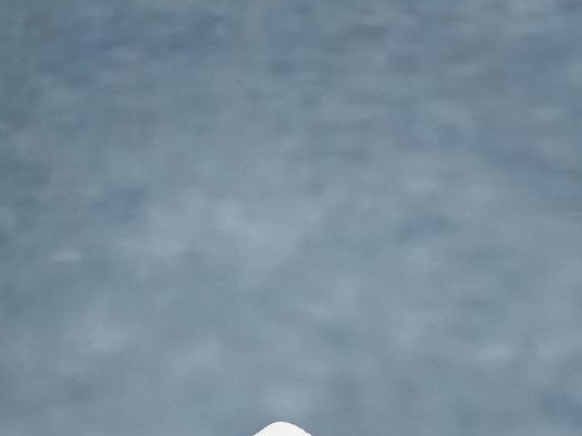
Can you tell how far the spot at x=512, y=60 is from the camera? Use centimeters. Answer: about 31.6cm
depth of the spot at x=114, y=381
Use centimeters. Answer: about 27.6cm
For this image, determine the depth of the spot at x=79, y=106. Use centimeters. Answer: about 32.5cm
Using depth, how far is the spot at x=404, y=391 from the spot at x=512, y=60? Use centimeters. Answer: about 8.3cm
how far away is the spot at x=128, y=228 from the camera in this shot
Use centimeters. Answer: about 30.0cm
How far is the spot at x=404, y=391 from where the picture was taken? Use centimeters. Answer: about 26.6cm
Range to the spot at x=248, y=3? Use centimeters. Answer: about 33.9cm
